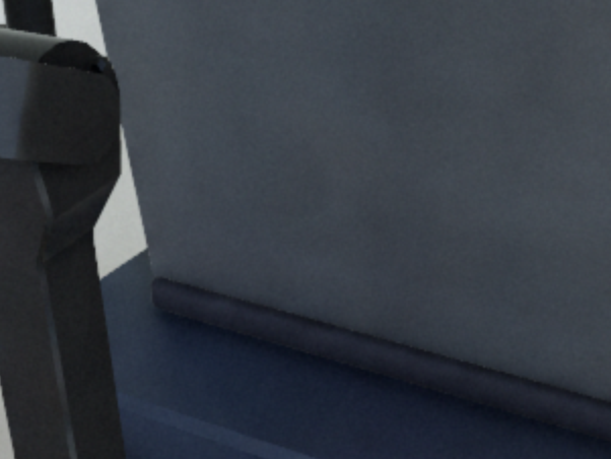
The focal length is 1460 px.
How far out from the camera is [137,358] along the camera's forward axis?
0.87 m

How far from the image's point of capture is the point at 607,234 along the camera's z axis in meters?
0.71

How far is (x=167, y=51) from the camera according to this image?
2.646 feet

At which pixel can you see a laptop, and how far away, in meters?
(301, 94), 0.770 meters

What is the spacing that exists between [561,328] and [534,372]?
0.04 m

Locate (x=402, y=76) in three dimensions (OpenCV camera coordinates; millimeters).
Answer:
(48, -75, 728)

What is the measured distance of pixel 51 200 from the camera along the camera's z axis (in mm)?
547

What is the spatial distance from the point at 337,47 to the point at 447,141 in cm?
7.2

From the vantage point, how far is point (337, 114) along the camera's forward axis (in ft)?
2.51

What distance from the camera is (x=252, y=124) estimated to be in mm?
801

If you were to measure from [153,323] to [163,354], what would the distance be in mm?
39

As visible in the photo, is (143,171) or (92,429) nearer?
(92,429)

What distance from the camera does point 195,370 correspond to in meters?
0.85

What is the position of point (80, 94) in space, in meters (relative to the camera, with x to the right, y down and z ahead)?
(-0.083, -0.050, 0.538)

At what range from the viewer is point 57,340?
1.939 ft

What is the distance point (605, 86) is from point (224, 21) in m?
0.21
